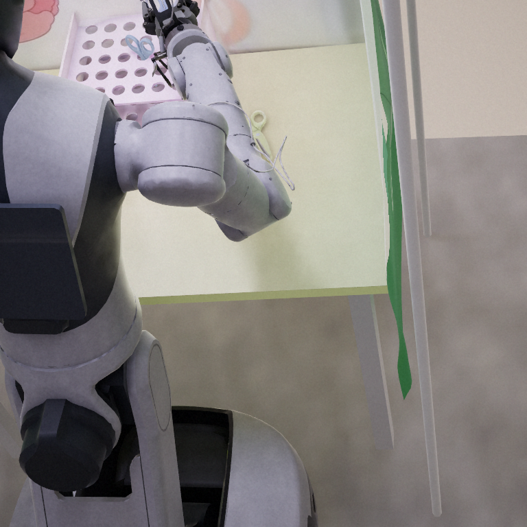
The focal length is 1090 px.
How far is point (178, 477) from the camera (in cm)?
192.9
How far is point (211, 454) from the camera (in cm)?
232.9
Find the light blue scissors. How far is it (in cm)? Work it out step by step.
Pixel: (145, 55)
Edge pixels: (131, 35), (150, 55)
Apparent size = √((150 − 131)² + (55 − 35)²) = 28 px
True size ≈ 5.3 cm
Depth = focal length × true size ÷ apparent size = 1090 × 5.3 ÷ 28 = 206.3 cm
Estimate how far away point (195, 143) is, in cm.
141.1
